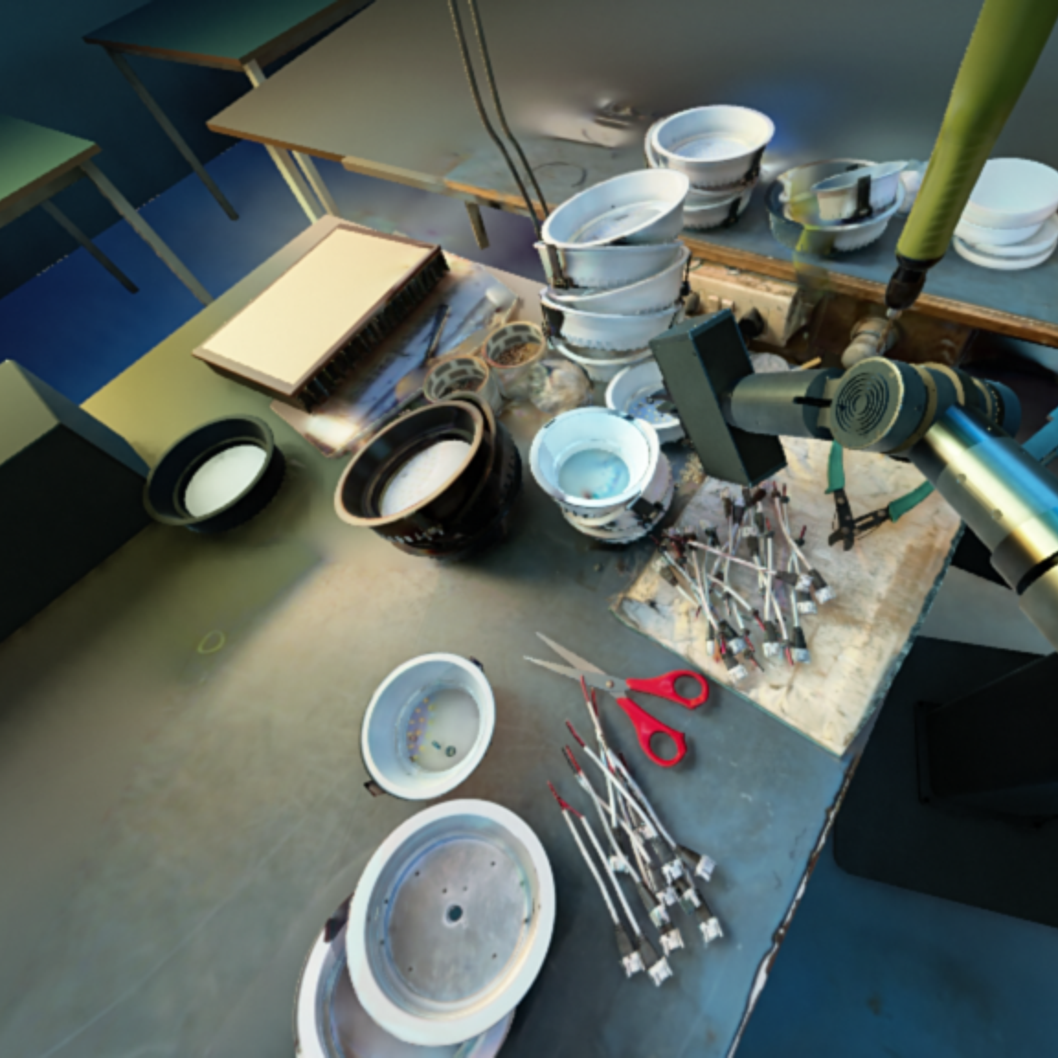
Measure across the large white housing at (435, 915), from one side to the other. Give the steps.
Physical span ~ 14.4 cm
Edges: (360, 878), (539, 967)
Span in pixels = sqrt((539 - 360)**2 + (967 - 878)**2) = 200 px
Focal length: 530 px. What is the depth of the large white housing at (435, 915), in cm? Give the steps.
Depth = focal length * physical span / span in pixels = 530 * 14.4 / 200 = 38.2 cm
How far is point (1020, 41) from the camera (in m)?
0.288
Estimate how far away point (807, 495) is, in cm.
56.8
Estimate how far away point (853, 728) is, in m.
0.451
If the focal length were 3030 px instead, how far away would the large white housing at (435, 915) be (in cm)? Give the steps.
Depth = focal length * physical span / span in pixels = 3030 * 14.4 / 200 = 218.2 cm
